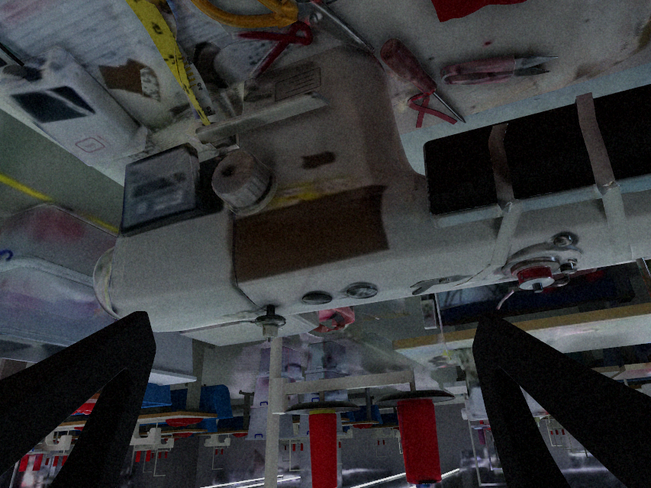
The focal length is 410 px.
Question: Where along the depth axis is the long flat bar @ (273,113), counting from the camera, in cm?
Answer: 32.9 cm

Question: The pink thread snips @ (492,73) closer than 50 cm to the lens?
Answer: yes

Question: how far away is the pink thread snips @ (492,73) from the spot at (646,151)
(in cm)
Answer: 20.5 cm

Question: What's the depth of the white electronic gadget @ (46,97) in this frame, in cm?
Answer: 37.0 cm

